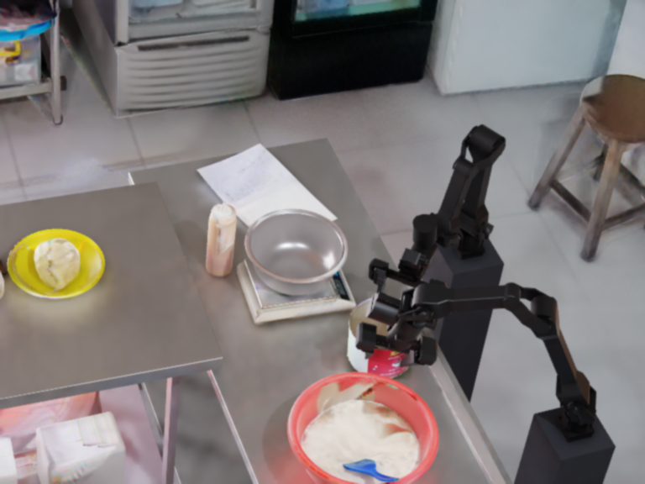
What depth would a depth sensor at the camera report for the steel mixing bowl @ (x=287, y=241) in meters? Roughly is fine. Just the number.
4.1

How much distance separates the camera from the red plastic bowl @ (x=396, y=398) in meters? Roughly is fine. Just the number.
3.8

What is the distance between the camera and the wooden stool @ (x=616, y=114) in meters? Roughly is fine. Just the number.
5.2

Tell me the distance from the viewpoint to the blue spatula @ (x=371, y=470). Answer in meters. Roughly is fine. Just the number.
3.7

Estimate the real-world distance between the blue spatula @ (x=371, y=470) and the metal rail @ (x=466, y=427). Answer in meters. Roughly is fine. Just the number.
0.3

